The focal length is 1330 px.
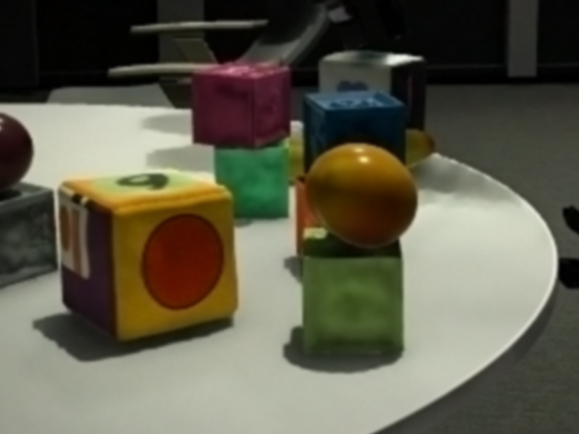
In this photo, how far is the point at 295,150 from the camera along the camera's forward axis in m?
1.08

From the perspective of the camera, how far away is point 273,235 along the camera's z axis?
3.091 feet

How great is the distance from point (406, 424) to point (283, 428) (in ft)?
0.20

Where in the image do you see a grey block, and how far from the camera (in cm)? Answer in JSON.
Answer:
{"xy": [25, 212], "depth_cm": 84.4}

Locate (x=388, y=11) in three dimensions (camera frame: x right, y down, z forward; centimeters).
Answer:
(9.3, -19.4, 124.7)

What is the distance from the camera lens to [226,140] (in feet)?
3.17

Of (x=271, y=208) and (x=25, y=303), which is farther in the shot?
(x=271, y=208)

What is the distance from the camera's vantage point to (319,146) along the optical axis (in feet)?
2.78

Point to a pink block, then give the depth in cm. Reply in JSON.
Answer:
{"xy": [239, 107], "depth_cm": 95.7}

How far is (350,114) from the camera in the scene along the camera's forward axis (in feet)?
2.72

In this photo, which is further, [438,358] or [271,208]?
[271,208]

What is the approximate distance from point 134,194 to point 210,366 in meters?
0.10

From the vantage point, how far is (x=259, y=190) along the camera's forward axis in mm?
978

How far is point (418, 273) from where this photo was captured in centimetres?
85.1

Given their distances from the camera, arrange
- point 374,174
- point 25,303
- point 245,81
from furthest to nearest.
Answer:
point 245,81 → point 25,303 → point 374,174

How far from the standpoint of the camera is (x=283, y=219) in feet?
3.22

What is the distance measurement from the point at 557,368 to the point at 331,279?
206.8 cm

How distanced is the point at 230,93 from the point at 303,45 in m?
1.97

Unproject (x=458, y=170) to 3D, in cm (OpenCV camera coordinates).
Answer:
(14.4, -3.9, 112.1)
